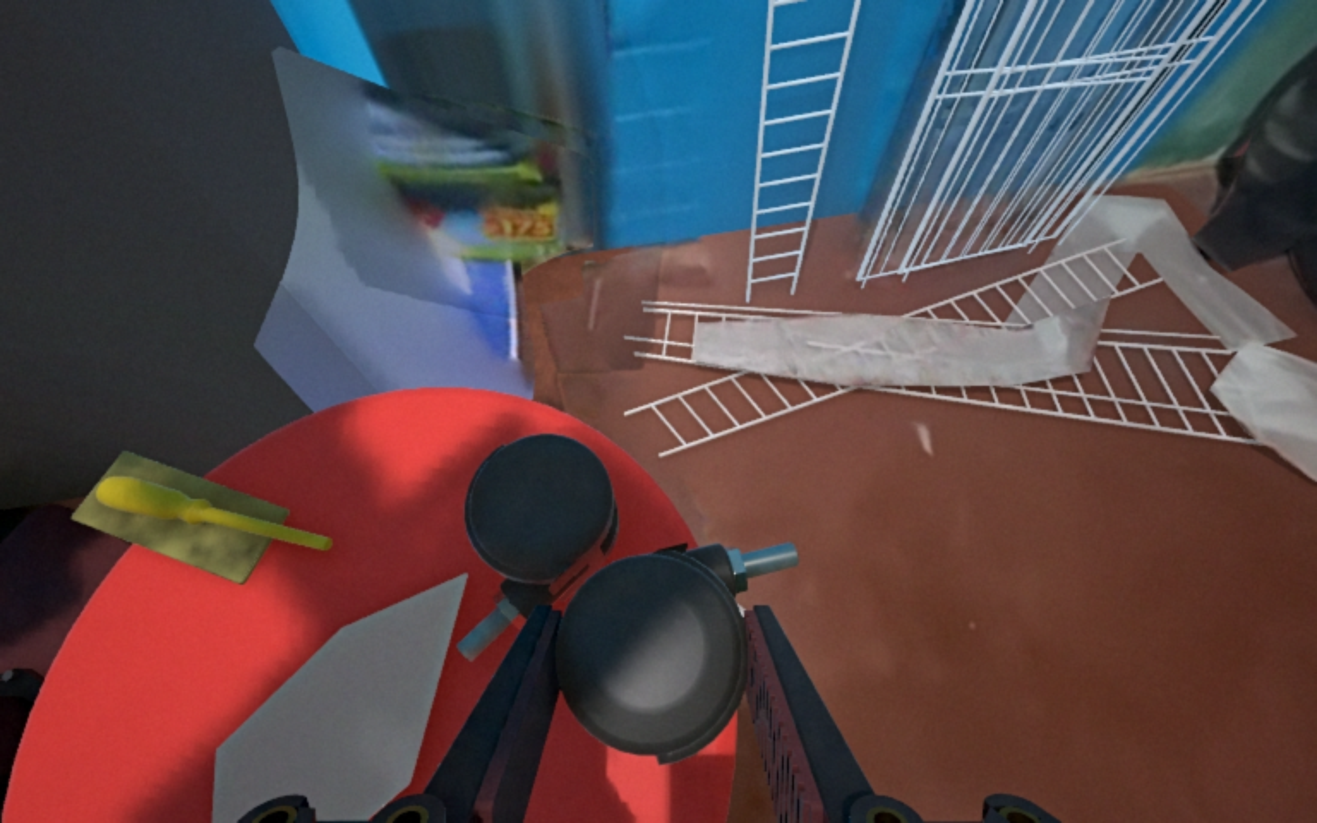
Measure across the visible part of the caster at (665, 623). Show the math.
Actual size: about 5.9 cm
Endpoints: (614, 748), (698, 546)
Apparent size = sqrt((698 - 614)^2 + (748 - 546)^2) = 219 px
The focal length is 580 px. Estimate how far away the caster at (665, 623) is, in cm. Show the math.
Distance = focal length * actual size / apparent size = 580 * 5.9 / 219 = 15.6 cm
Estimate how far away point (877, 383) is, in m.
0.74
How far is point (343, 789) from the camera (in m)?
0.19
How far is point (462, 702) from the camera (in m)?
0.21
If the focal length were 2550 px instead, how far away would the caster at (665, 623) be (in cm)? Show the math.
Distance = focal length * actual size / apparent size = 2550 * 5.9 / 219 = 68.7 cm
